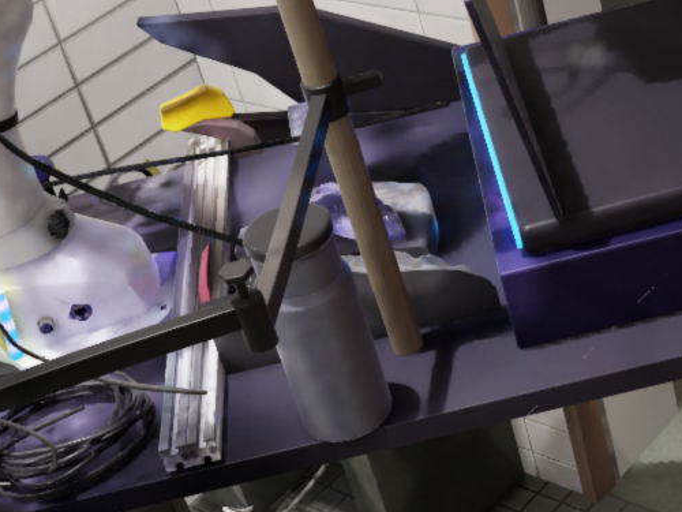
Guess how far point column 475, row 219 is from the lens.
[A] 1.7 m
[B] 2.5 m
A
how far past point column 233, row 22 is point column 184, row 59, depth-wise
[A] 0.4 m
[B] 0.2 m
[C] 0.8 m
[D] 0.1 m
C
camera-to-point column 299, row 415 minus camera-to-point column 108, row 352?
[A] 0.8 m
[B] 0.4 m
B
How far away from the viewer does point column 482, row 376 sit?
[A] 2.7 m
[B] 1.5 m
B
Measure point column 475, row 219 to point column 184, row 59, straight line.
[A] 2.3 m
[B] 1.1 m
B
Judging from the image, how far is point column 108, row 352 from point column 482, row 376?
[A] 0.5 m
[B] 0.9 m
A
